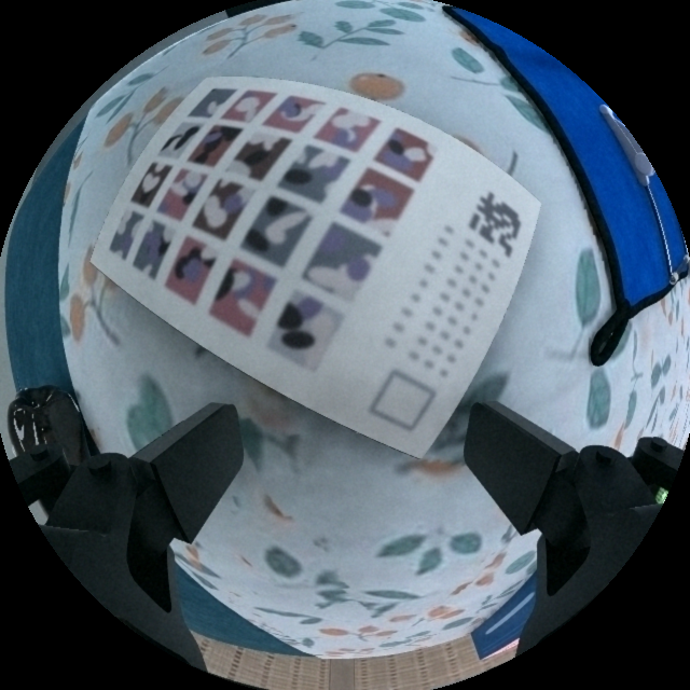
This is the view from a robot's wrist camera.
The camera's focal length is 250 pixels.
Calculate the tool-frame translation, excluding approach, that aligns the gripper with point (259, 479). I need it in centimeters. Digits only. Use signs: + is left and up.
(+3.8, -2.8)

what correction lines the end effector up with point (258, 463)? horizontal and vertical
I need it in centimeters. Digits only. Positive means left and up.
(+3.7, -2.0)

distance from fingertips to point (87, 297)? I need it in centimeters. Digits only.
14.6

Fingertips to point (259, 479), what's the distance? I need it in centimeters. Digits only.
4.8

